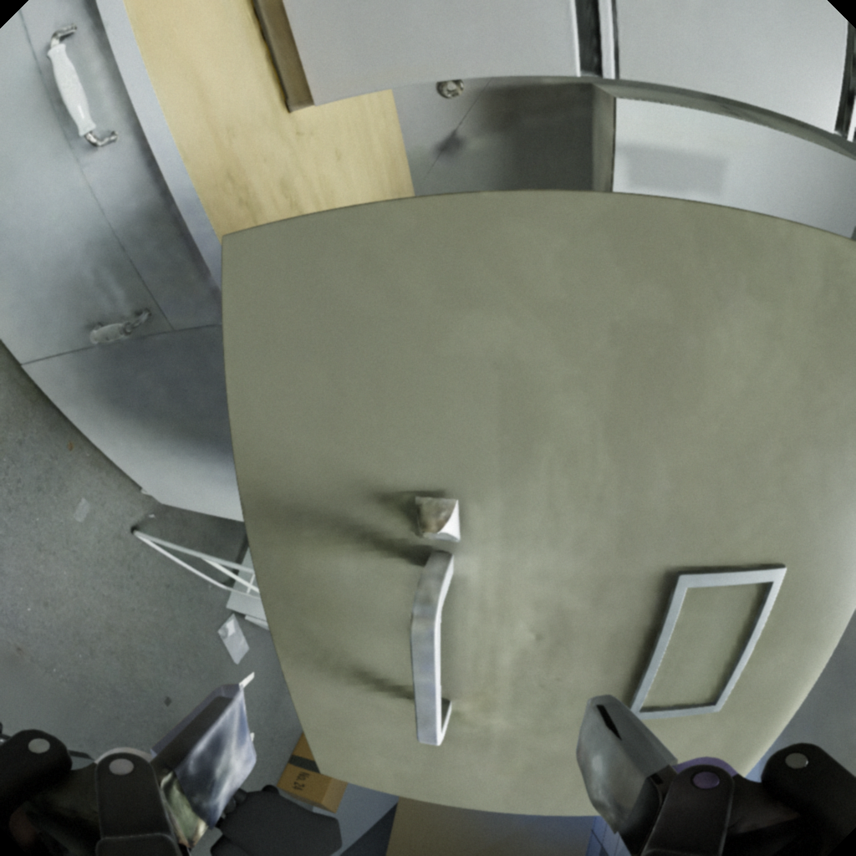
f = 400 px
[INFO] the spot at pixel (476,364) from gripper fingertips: 10.7 centimeters
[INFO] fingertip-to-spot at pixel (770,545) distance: 14.3 centimeters
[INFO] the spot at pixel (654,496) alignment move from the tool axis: 8.2 centimeters right, 5.8 centimeters up
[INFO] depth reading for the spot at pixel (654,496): 12.2 centimeters
